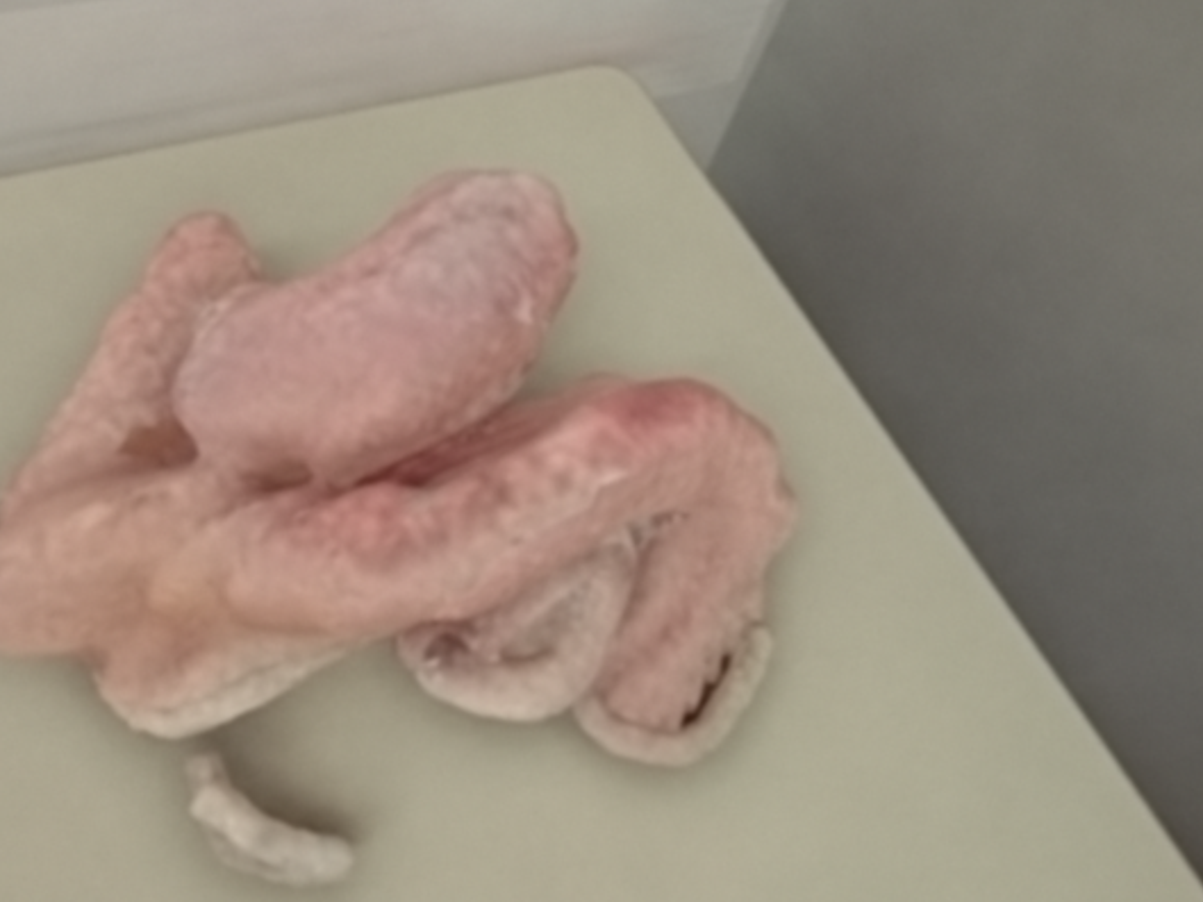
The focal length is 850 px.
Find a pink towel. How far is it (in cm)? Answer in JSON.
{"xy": [637, 546], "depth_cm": 18.5}
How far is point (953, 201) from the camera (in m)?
0.280
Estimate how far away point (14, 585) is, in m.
0.137
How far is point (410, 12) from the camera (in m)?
0.241
